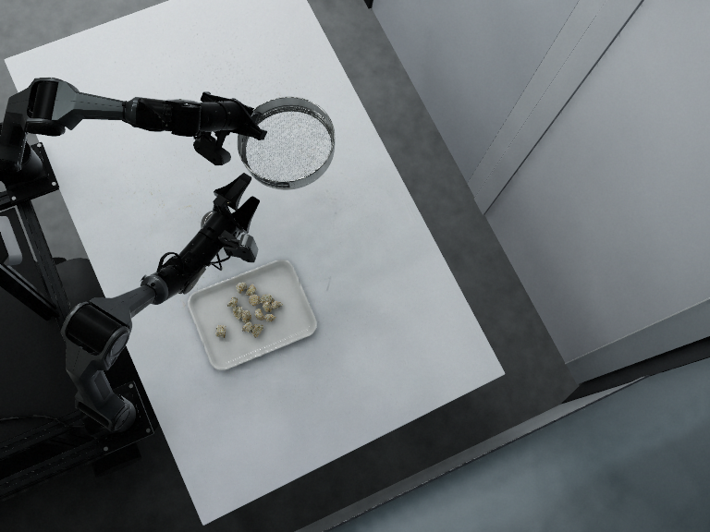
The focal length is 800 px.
Estimate how far from the lens the spot at (428, 107) is. 2.84 metres
The white tray located at (295, 322) is how far from the camera? 1.84 metres
what depth is the silver metal sieve located at (299, 102) at 1.71 metres
